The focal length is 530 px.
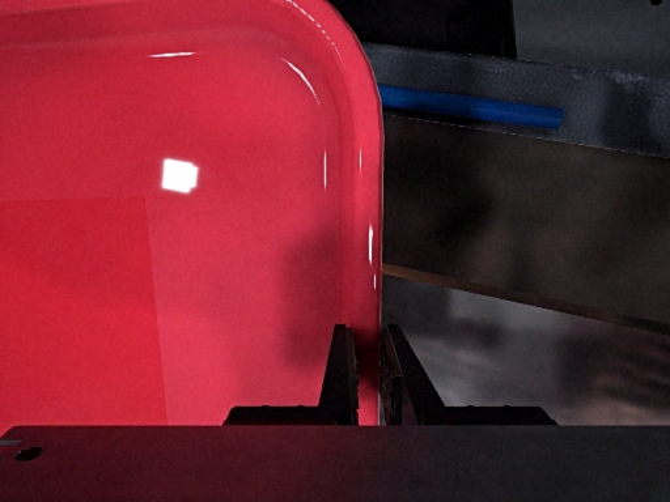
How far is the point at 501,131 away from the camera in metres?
0.374

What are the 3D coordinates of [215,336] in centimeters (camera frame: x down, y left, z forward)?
(3.7, 5.2, 23.1)

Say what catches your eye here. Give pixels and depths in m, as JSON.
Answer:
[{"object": "blue rod", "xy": [415, 98], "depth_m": 0.375}]

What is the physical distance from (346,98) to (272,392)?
0.410 ft

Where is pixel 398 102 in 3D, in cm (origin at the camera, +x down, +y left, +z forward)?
(-10.6, -4.5, 38.0)

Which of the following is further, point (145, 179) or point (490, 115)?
point (490, 115)

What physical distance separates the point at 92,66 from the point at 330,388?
0.585 feet

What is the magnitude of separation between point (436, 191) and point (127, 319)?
0.246 metres

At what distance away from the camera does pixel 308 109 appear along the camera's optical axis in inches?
7.94

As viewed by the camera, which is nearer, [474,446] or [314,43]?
[474,446]

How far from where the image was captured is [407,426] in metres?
0.101

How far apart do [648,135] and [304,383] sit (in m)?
0.282

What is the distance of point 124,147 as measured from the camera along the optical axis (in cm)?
22.9

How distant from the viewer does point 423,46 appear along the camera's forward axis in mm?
949

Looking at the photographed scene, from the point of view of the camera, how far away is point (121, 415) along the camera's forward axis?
253 millimetres

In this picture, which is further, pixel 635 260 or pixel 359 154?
pixel 635 260

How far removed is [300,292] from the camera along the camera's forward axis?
8.46 inches

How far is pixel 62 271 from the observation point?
250mm
